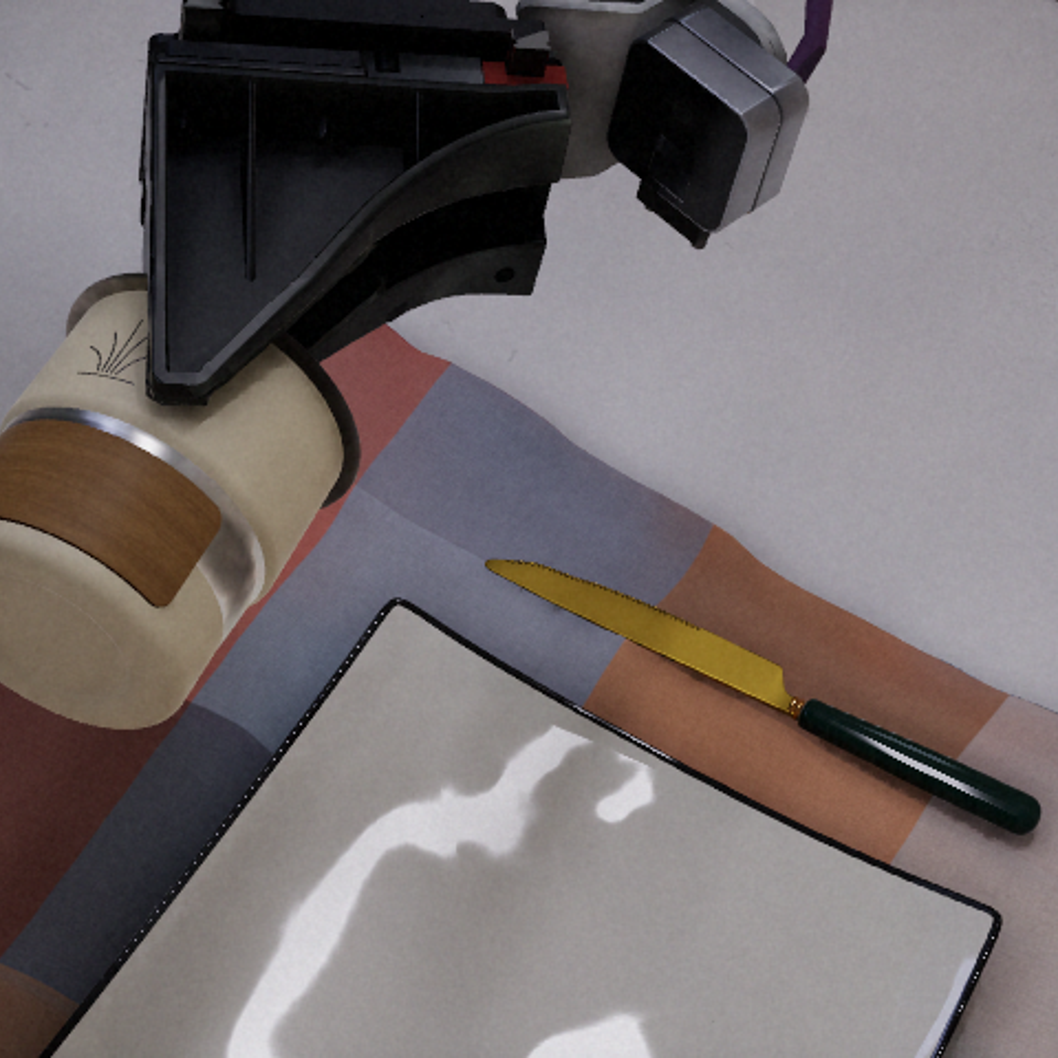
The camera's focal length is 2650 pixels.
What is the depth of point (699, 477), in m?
0.915
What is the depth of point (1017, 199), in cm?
102.4
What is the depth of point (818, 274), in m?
0.983
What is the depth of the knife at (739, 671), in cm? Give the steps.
Actual size ≈ 18.9 cm
Edges: (518, 559), (1037, 822)
Apparent size = √((1037 − 518)² + (822 − 559)²) = 582 px
Depth = focal length × actual size / apparent size = 2650 × 18.9 / 582 = 86.1 cm
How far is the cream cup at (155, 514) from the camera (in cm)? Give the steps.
Actual size ≈ 7.2 cm
Edges: (4, 417), (269, 588)
Apparent size = √((269 − 4)² + (588 − 417)²) = 315 px
Depth = focal length × actual size / apparent size = 2650 × 7.2 / 315 = 60.6 cm
